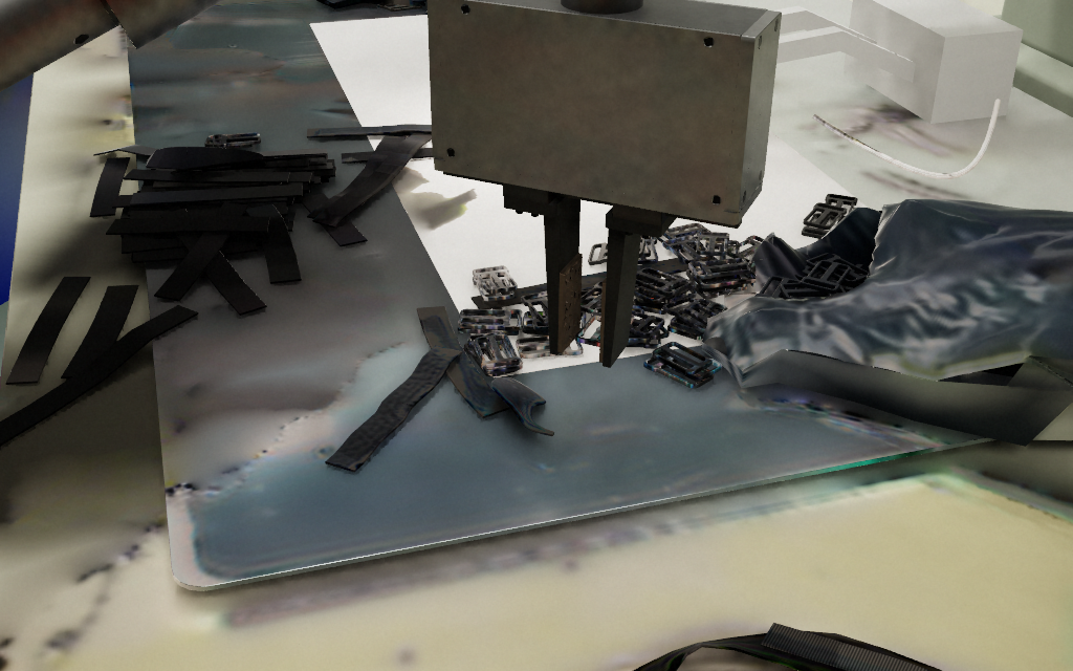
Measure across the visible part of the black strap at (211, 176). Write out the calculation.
Actual span ~ 11.1 cm
Endpoints: (125, 175), (287, 178)
Span in pixels = sqrt((287 - 125)**2 + (178 - 175)**2) = 162 px
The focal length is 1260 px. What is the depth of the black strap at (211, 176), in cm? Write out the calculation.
Distance = focal length * actual span / span in pixels = 1260 * 11.1 / 162 = 86.3 cm
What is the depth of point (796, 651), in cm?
49.1
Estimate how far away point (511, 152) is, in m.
0.57
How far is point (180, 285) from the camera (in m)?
0.75
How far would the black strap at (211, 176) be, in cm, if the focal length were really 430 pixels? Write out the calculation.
Distance = focal length * actual span / span in pixels = 430 * 11.1 / 162 = 29.5 cm
